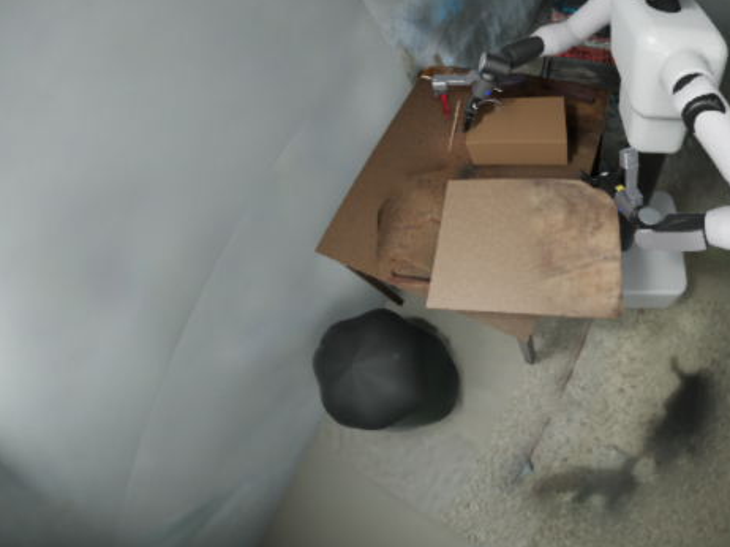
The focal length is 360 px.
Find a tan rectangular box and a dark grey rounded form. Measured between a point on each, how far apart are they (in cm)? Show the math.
Tan rectangular box: pixel (544, 122), depth ≈ 93.7 cm
Dark grey rounded form: pixel (402, 367), depth ≈ 115.6 cm
Offset across the image ≈ 86.3 cm
Depth offset = 115.6 − 93.7 = 21.9 cm
Straight-line distance = √(offset across the image² + depth offset²) = √(86.3² + 21.9²) = 89.0 cm
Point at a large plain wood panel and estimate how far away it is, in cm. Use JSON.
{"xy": [541, 242], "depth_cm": 93.0}
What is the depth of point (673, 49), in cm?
38.2
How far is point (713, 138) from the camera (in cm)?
37.7
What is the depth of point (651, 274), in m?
1.148
